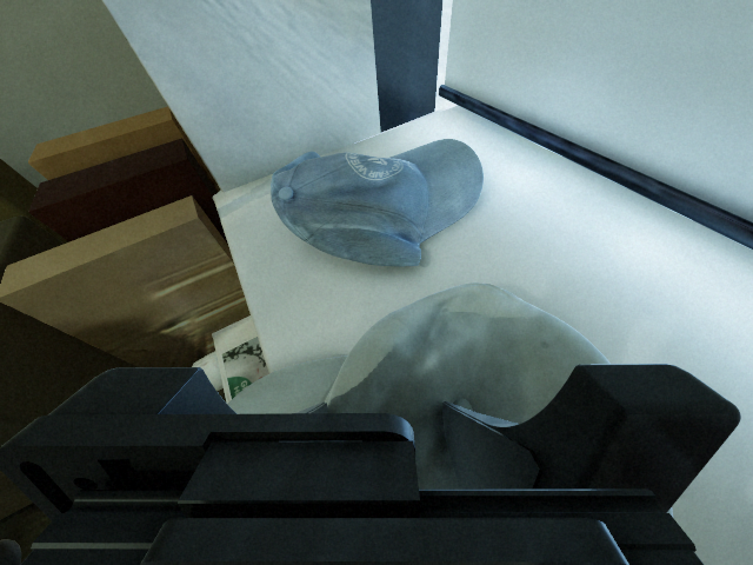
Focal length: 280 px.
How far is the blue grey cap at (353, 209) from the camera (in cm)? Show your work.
Physical size ≈ 22.4 cm
Edge pixels: (278, 216), (478, 198)
Size in pixels = √((478 − 278)² + (216 − 198)²) = 201 px
Distance from the camera = focal length × physical size / size in pixels = 280 × 22.4 / 201 = 31.2 cm
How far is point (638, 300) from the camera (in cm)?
23.9
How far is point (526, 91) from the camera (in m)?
0.330
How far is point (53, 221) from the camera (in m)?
0.613
